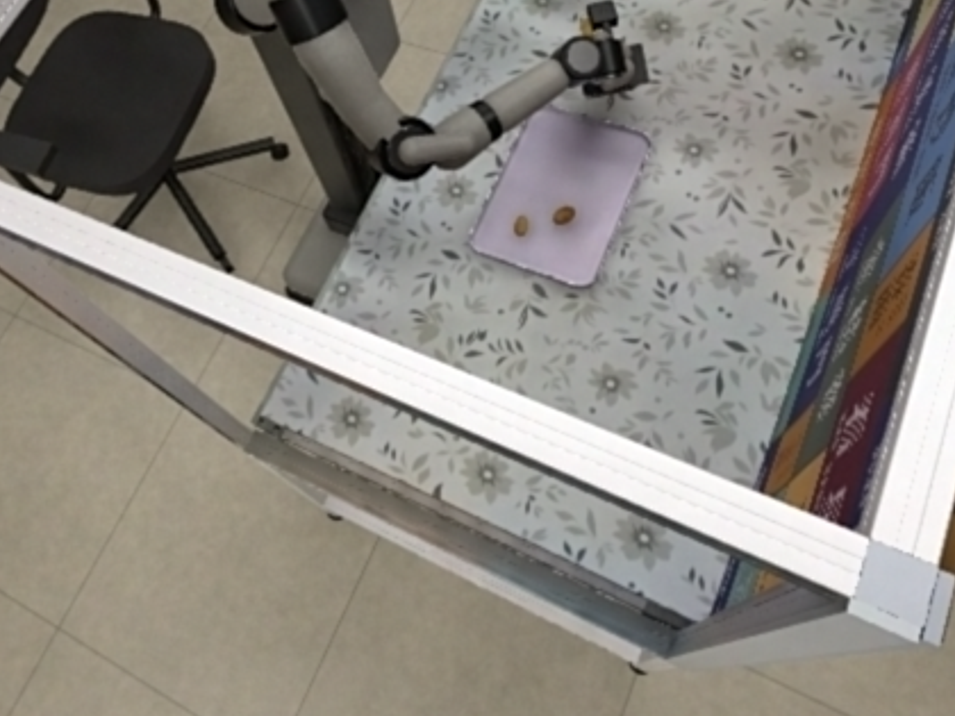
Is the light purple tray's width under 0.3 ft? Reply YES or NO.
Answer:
NO
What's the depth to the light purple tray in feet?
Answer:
4.8
